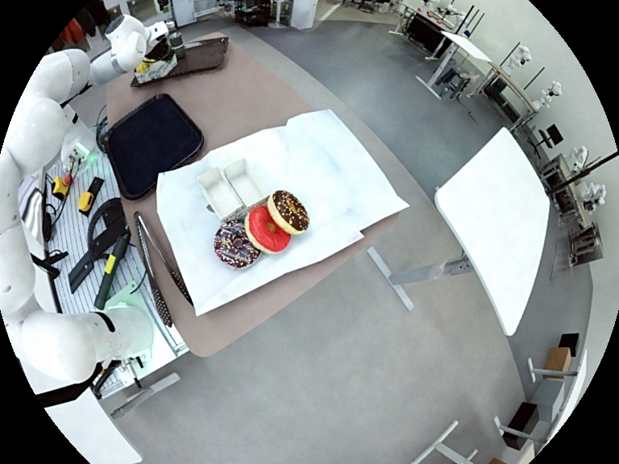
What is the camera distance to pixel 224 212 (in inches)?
17.65

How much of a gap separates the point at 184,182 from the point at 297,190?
262 millimetres

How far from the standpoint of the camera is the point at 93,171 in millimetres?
559

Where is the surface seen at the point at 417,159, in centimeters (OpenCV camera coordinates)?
(99.4, -66.6, 179.0)

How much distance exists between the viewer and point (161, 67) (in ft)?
1.672

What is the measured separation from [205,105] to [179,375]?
1.462 m

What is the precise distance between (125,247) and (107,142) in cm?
34.1

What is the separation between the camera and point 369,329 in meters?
1.295

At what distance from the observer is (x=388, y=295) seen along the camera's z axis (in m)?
1.382

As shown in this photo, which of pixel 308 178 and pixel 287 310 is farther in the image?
pixel 287 310

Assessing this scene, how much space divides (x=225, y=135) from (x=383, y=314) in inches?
53.34

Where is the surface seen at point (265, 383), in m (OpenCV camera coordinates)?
(-0.267, 0.918, 1.099)

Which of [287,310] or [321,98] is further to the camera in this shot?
[321,98]

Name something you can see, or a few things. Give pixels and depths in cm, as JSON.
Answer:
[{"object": "dark blue tray", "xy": [141, 160], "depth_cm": 44.7}, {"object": "paper donut holder", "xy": [213, 182], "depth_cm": 45.5}, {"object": "chocolate donut", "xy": [238, 258], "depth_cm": 38.8}, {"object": "brown tray", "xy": [205, 55], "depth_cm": 61.7}]

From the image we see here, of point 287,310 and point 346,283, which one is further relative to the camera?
point 346,283

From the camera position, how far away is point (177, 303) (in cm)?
38.8

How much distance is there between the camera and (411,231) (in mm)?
1552

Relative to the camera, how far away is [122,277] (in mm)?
495
